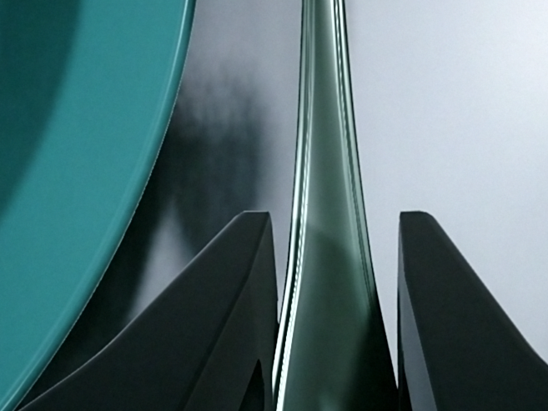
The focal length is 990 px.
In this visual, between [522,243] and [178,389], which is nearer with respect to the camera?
[178,389]

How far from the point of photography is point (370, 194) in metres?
0.177

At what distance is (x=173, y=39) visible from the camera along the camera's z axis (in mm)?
150

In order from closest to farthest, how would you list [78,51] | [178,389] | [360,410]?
[178,389]
[360,410]
[78,51]

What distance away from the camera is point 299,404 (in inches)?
3.81

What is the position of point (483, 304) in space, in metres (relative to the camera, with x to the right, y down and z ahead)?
(0.015, 0.007, 0.071)

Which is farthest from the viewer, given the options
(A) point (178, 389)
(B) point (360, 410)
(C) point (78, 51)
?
(C) point (78, 51)

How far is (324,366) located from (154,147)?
59 millimetres

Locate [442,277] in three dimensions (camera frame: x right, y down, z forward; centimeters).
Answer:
(1.3, 0.6, 7.7)

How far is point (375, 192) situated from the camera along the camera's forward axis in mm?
177

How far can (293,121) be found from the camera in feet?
0.597

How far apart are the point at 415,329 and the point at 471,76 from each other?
0.388 feet

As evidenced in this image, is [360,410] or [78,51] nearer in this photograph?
[360,410]

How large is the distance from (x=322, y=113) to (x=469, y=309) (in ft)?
0.119

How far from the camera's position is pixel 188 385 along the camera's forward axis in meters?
0.061

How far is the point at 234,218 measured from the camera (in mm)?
94

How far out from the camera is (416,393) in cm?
7.1

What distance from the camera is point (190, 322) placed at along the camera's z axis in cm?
7.0

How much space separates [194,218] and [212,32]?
36mm

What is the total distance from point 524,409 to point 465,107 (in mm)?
128

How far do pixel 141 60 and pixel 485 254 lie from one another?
0.067 meters

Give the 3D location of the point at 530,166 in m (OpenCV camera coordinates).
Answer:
(0.046, -0.007, 0.175)
